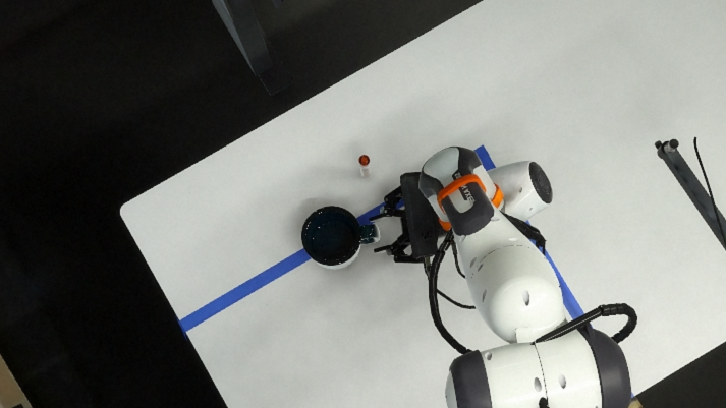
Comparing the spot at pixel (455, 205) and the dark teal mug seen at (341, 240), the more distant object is the dark teal mug seen at (341, 240).
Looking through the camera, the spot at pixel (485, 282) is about 1.3 m away.
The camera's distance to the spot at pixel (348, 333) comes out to 1.9 m.
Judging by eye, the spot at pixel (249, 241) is 1.9 m from the camera.
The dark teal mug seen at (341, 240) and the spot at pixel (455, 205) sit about 0.5 m from each other.
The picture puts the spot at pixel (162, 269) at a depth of 1.9 m.
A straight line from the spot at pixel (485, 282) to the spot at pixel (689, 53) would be 0.9 m long.
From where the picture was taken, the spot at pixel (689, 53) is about 1.9 m away.
